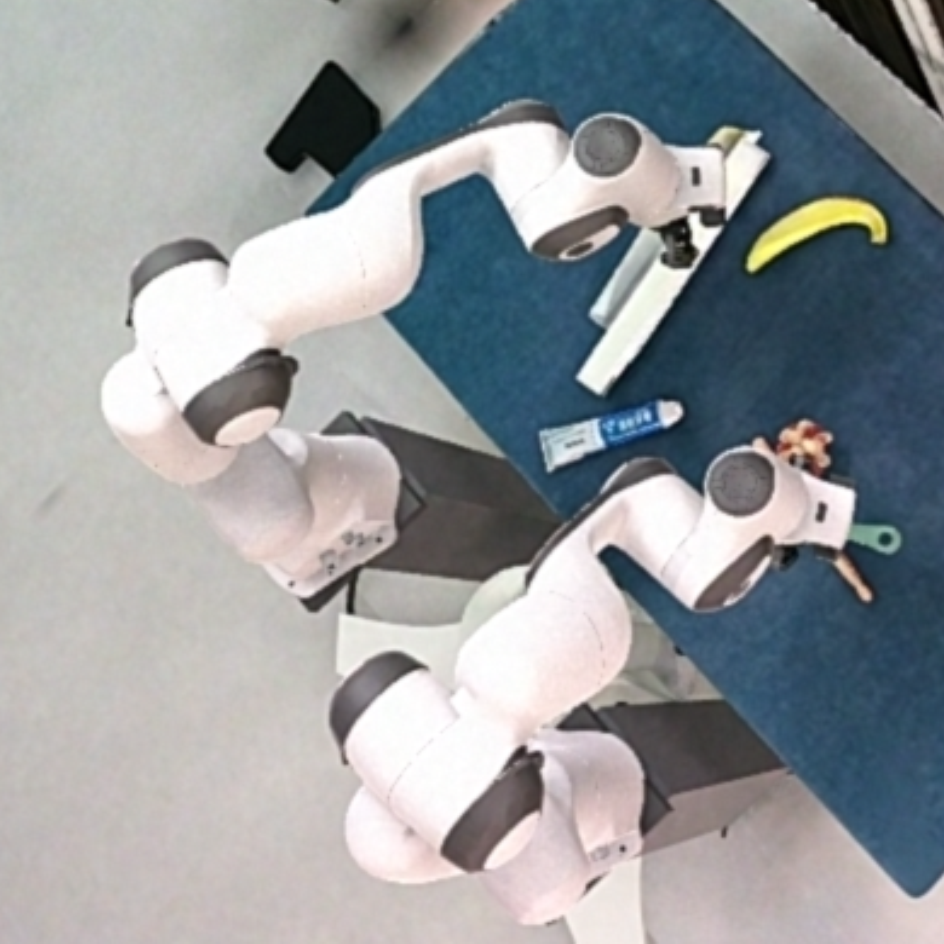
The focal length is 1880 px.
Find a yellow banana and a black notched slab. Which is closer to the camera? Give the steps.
Yellow banana: at (860, 211), depth ≈ 234.4 cm
Black notched slab: at (327, 131), depth ≈ 338.4 cm
Comparison: 234.4 < 338.4
Answer: yellow banana
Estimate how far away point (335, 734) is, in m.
1.678
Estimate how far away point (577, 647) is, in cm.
168.8
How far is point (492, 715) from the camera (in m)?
1.653
